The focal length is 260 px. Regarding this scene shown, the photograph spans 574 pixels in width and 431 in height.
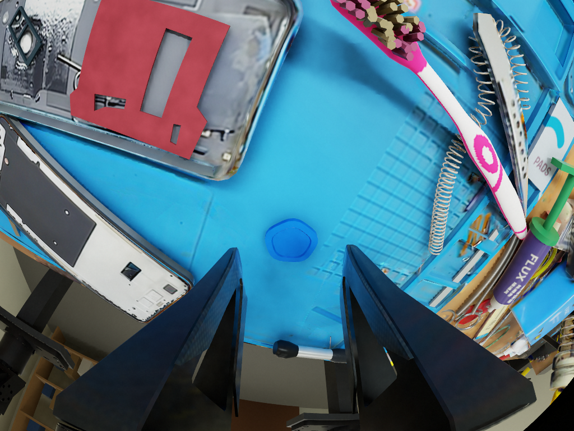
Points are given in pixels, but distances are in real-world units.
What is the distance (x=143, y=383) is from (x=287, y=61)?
0.347ft

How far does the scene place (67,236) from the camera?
12.2 cm

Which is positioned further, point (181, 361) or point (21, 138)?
point (21, 138)

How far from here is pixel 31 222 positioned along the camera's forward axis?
115 mm

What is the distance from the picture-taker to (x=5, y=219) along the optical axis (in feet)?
0.411

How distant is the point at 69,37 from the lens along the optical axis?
0.067 m

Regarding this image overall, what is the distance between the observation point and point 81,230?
11.9cm

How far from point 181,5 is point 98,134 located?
64 mm

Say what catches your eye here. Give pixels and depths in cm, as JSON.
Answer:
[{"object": "blue rounded pentagon", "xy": [287, 238], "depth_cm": 12.9}, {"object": "pink white toothbrush", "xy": [406, 50], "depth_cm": 5.8}, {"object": "purple flux tube", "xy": [508, 285], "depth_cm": 14.5}, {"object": "long silver metal strip", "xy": [518, 148], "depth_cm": 9.3}, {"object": "flat red plate", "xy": [127, 46], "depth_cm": 7.3}]

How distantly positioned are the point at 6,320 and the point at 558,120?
685 mm

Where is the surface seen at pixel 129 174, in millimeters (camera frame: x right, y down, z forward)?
(-77, -20, 112)

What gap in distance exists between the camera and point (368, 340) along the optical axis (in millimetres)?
83

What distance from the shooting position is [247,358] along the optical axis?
1668mm

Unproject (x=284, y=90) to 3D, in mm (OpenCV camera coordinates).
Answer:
(-1, -48, 94)

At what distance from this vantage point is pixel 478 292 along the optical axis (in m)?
0.163

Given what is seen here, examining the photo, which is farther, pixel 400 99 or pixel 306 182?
pixel 306 182

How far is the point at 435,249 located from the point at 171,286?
0.158m

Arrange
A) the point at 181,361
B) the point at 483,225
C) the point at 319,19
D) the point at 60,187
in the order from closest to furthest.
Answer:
the point at 181,361, the point at 319,19, the point at 60,187, the point at 483,225
